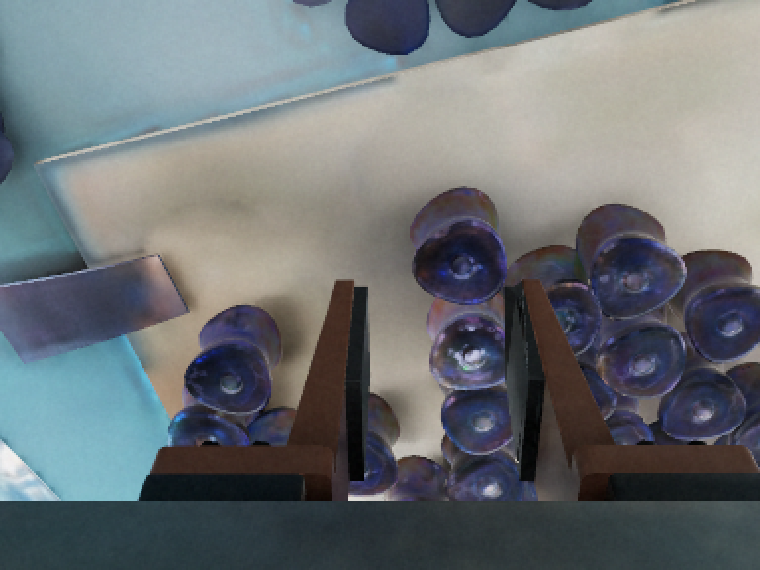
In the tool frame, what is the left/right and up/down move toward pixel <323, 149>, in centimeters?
left: 2.8 centimeters, then up: 3.0 centimeters
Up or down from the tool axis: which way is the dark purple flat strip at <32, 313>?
down
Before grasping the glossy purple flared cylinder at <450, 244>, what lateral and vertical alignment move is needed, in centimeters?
right: 0.3 centimeters, then up: 1.4 centimeters
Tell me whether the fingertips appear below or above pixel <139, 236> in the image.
below
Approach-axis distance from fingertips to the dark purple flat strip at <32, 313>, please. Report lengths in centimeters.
around 3.7 centimeters
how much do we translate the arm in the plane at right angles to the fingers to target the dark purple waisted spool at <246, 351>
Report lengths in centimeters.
left: 4.8 centimeters, then down: 1.6 centimeters
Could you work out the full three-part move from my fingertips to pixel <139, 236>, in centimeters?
left: 7.8 centimeters, then up: 0.6 centimeters, then forward: 3.6 centimeters
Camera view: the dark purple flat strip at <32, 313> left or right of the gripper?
left
